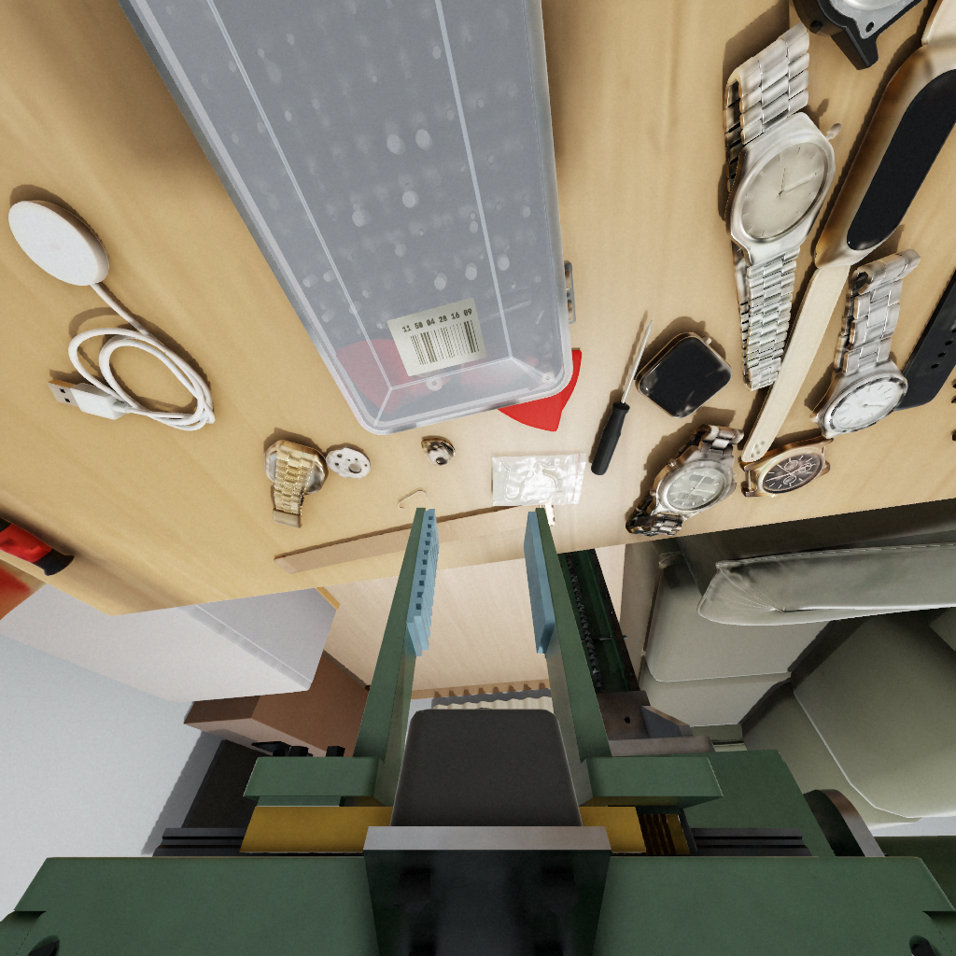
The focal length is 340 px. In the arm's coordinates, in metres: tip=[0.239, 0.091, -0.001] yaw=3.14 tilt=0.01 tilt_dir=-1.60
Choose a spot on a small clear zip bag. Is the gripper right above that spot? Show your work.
Small clear zip bag: at (544, 479)
Where the gripper would land: (479, 425)
Offset right in the image ≈ 0.042 m
Offset up in the image ≈ -0.037 m
Image right, in the arm's axes = (cos(yaw), sin(yaw)) = (cos(3.14), sin(3.14)) = (-1.000, 0.002)
Image up, in the arm's axes = (-sin(yaw), cos(yaw)) = (-0.002, -1.000)
Move = offset right · image right + offset up · image up = 0.042 · (-1.000, 0.002) + (-0.037) · (-0.002, -1.000) = (-0.042, 0.037) m
New position = tip + move = (0.239, 0.091) + (-0.042, 0.037) = (0.197, 0.128) m
Distance to move = √((-0.042)² + 0.037²) = 0.056 m
Lined up (within 0.02 m)? 0.056 ≥ 0.02, so no
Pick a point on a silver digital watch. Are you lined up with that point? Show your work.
Silver digital watch: at (686, 490)
Where the gripper would land: (479, 425)
Offset right in the image ≈ 0.127 m
Offset up in the image ≈ -0.033 m
Image right, in the arm's axes = (cos(yaw), sin(yaw)) = (cos(3.14), sin(3.14)) = (-1.000, 0.002)
Image up, in the arm's axes = (-sin(yaw), cos(yaw)) = (-0.002, -1.000)
Move = offset right · image right + offset up · image up = 0.127 · (-1.000, 0.002) + (-0.033) · (-0.002, -1.000) = (-0.127, 0.033) m
New position = tip + move = (0.239, 0.091) + (-0.127, 0.033) = (0.112, 0.124) m
Distance to move = √((-0.127)² + 0.033²) = 0.131 m
Lined up (within 0.02 m)? 0.131 ≥ 0.02, so no
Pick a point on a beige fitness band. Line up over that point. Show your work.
Beige fitness band: at (852, 232)
Where the gripper would land: (479, 425)
Offset right in the image ≈ 0.144 m
Offset up in the image ≈ 0.095 m
Image right, in the arm's axes = (cos(yaw), sin(yaw)) = (cos(3.14), sin(3.14)) = (-1.000, 0.002)
Image up, in the arm's axes = (-sin(yaw), cos(yaw)) = (-0.002, -1.000)
Move = offset right · image right + offset up · image up = 0.144 · (-1.000, 0.002) + 0.095 · (-0.002, -1.000) = (-0.144, -0.095) m
New position = tip + move = (0.239, 0.091) + (-0.144, -0.095) = (0.095, -0.004) m
Distance to move = √((-0.144)² + (-0.095)²) = 0.173 m
Lined up to begin with (within 0.02 m)? 0.173 ≥ 0.02, so no
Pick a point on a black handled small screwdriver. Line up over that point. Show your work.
Black handled small screwdriver: at (605, 444)
Where the gripper would land: (479, 425)
Offset right in the image ≈ 0.074 m
Offset up in the image ≈ -0.007 m
Image right, in the arm's axes = (cos(yaw), sin(yaw)) = (cos(3.14), sin(3.14)) = (-1.000, 0.002)
Image up, in the arm's axes = (-sin(yaw), cos(yaw)) = (-0.002, -1.000)
Move = offset right · image right + offset up · image up = 0.074 · (-1.000, 0.002) + (-0.007) · (-0.002, -1.000) = (-0.074, 0.007) m
New position = tip + move = (0.239, 0.091) + (-0.074, 0.007) = (0.165, 0.098) m
Distance to move = √((-0.074)² + 0.007²) = 0.074 m
Lined up to begin with (within 0.02 m)? 0.074 ≥ 0.02, so no
